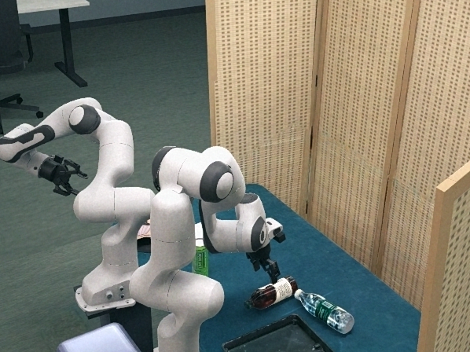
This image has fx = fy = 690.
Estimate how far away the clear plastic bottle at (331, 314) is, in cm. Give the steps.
Physical size ≈ 21.2 cm
Opposite edges: (298, 295), (352, 327)
Size in the image = √((352 - 298)² + (327 - 295)²) = 63 px
Depth = focal length · physical size / size in the image = 690 · 21.2 / 63 = 232.2 cm
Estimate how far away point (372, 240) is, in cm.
300.7
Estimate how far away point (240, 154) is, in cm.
297.9
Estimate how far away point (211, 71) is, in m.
2.75
